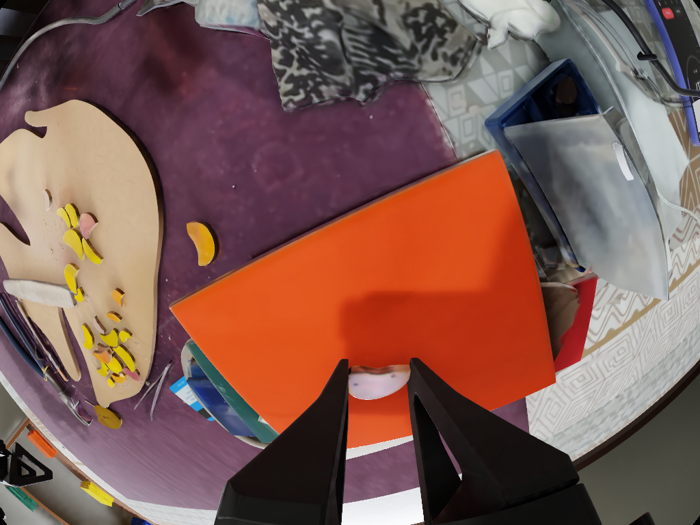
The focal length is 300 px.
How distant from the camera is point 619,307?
0.199 meters

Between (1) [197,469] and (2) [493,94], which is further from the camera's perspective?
(1) [197,469]

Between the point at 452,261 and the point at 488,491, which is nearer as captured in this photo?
the point at 488,491

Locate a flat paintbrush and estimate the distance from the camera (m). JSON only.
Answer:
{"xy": [33, 328], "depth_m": 0.208}

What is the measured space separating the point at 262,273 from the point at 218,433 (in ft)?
0.819

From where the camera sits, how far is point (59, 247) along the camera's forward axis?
17.2cm

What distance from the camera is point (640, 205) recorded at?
8.4 cm

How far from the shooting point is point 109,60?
0.127m

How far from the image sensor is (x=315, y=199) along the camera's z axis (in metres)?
0.168

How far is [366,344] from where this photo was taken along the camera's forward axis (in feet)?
0.401

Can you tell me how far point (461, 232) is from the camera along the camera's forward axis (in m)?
0.104

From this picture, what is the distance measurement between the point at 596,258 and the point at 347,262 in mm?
155

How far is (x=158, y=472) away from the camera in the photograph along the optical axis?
0.319 meters

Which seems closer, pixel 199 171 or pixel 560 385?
pixel 199 171

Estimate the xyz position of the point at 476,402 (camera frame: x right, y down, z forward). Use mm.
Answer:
(68, 75, 137)

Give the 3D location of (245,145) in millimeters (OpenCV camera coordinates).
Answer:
(-61, -68, 156)

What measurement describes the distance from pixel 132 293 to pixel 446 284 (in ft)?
0.717

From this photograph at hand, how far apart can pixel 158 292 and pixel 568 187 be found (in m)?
0.276
